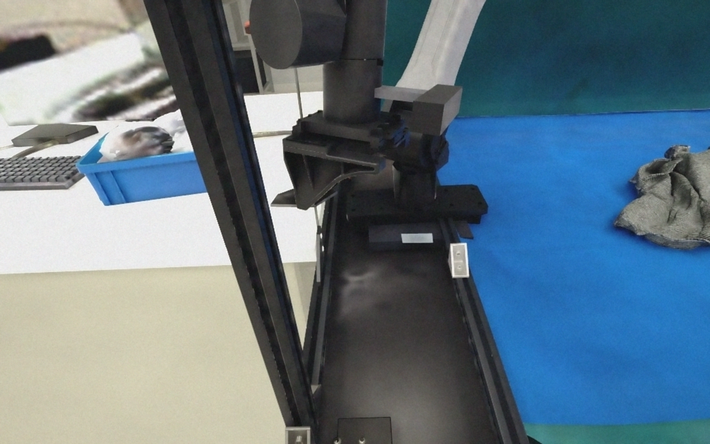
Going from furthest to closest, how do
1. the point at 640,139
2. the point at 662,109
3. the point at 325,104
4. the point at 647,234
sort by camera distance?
1. the point at 662,109
2. the point at 640,139
3. the point at 647,234
4. the point at 325,104

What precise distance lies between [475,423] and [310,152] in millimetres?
280

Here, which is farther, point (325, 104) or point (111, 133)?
point (111, 133)

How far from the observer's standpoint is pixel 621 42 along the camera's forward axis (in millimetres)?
787

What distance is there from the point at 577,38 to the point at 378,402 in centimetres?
83.5

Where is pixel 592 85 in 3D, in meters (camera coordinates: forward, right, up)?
(0.826, 0.524, 0.301)

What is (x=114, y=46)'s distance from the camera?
793 millimetres

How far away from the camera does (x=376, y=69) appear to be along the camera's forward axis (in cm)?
33.5

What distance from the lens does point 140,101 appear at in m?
0.860

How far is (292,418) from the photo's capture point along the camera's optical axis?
0.273m

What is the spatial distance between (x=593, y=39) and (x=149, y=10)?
3.042ft

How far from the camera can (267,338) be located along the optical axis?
0.221m

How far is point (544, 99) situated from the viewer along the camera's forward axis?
2.749ft

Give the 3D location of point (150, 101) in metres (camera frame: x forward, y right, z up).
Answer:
(0.860, -0.469, 0.277)

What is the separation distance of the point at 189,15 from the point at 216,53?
0.014 metres

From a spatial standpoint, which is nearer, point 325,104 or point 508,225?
point 325,104

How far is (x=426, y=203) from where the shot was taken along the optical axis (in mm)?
521
